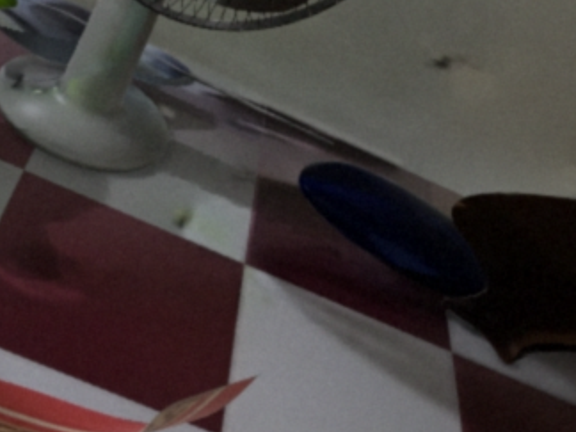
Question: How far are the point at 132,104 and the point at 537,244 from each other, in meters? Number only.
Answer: 0.66

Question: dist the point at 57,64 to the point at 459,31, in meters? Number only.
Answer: 0.63

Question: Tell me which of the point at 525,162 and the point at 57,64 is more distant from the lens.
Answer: point at 525,162

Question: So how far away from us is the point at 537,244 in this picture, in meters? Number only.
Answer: 1.68

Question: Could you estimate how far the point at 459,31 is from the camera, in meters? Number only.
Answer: 1.68

